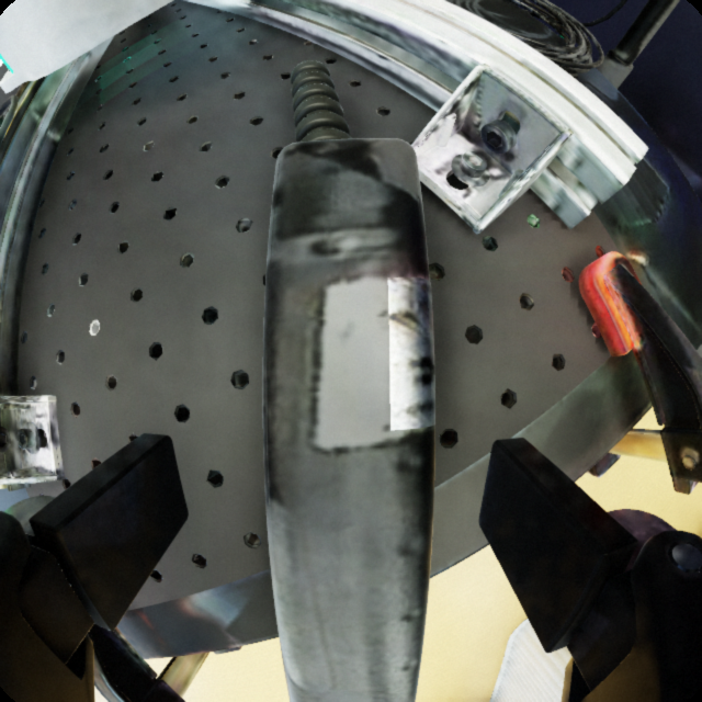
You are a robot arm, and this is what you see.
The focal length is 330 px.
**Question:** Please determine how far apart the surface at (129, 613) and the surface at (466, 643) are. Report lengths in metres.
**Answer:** It's about 0.241 m.

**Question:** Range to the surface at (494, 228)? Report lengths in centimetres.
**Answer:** Depth: 11.4 cm.

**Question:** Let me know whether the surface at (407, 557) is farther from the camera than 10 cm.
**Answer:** No

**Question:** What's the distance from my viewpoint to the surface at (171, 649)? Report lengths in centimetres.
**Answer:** About 10.3 cm from the camera.

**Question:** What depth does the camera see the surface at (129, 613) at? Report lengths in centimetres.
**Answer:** I'd estimate 10.5 cm.

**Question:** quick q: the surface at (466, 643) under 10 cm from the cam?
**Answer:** No

